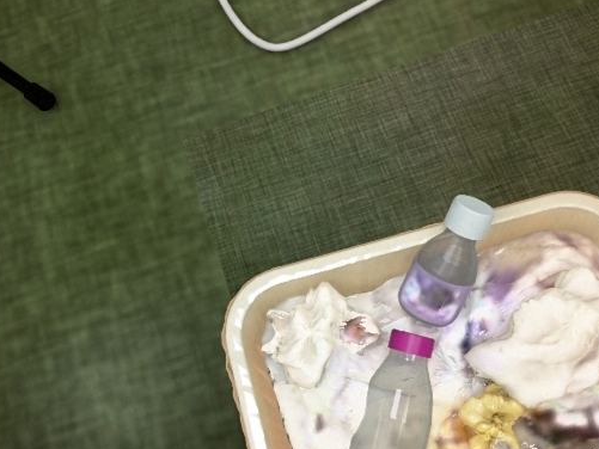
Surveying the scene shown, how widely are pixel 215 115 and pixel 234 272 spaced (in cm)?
23.9

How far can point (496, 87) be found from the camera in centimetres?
108.3

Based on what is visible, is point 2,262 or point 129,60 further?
point 129,60

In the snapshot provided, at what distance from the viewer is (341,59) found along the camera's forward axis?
1.121m

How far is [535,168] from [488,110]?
104 millimetres

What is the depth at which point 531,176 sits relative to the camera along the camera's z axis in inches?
40.58

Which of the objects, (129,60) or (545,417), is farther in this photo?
(129,60)

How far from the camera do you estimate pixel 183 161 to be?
1.079m

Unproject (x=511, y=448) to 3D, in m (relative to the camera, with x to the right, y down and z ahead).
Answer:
(0.158, 0.167, 0.589)

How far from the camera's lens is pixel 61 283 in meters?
1.026

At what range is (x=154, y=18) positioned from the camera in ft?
3.853

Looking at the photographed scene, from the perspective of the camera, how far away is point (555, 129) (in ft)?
3.454

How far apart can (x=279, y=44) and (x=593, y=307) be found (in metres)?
0.690

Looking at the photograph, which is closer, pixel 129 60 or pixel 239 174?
pixel 239 174

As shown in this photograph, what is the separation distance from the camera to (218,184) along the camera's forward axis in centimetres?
106.2

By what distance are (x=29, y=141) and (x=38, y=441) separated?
42.5 cm

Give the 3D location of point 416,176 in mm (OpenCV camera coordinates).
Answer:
(156, -65, 1044)
